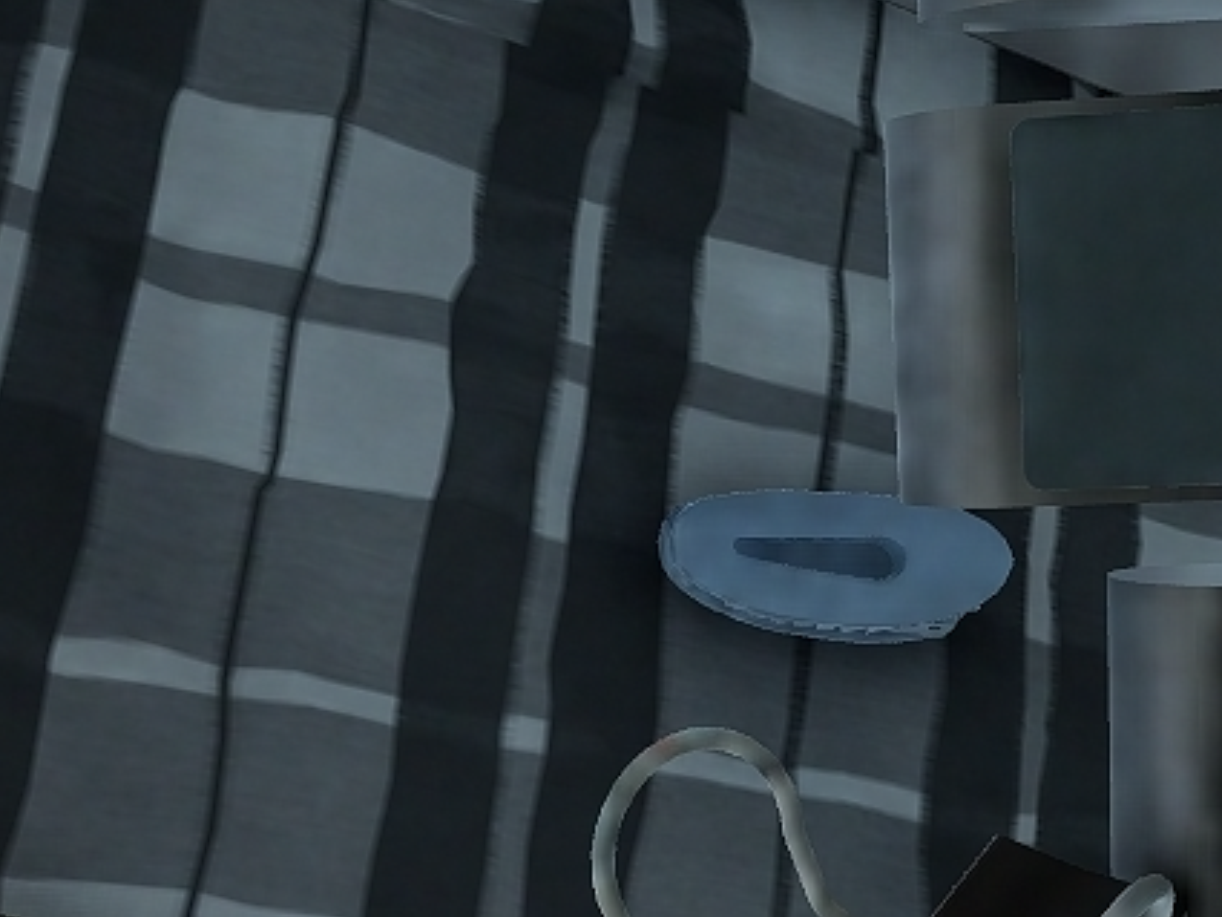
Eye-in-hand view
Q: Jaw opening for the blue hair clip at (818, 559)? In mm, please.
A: The blue hair clip at (818, 559): about 17 mm.
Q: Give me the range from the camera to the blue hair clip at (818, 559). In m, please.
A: About 0.220 m.
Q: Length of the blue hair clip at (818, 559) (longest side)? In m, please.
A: Roughly 0.038 m at its longest.
